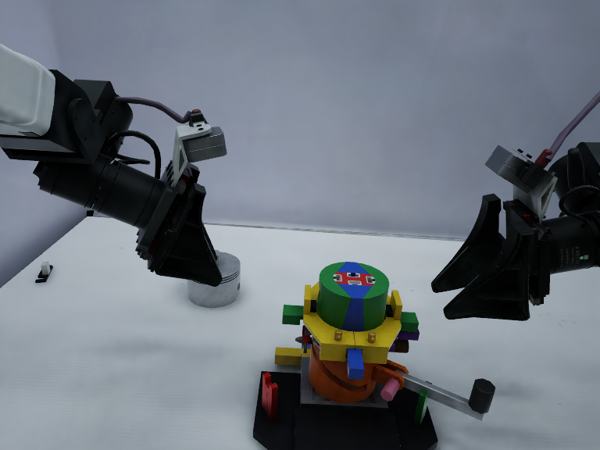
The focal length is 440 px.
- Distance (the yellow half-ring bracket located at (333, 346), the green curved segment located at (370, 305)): 5.6 centimeters
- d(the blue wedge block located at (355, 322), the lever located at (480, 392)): 13.8 centimeters
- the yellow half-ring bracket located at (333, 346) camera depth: 44.6 centimeters
